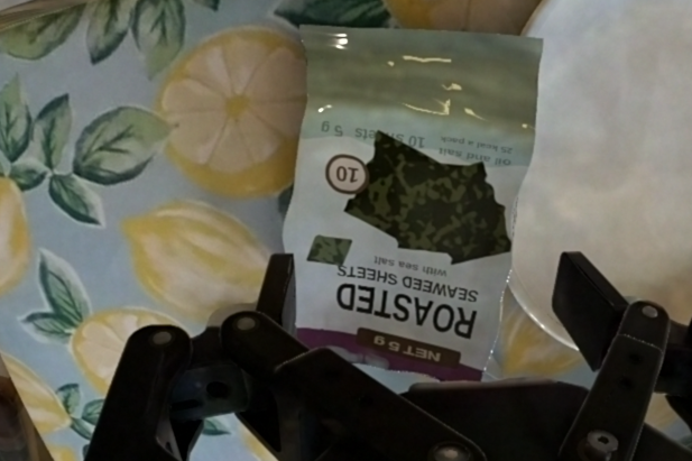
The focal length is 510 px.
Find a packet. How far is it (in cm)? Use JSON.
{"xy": [428, 182], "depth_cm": 16.9}
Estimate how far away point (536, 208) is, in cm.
22.1
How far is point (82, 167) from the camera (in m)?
0.222
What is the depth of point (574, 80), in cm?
20.2
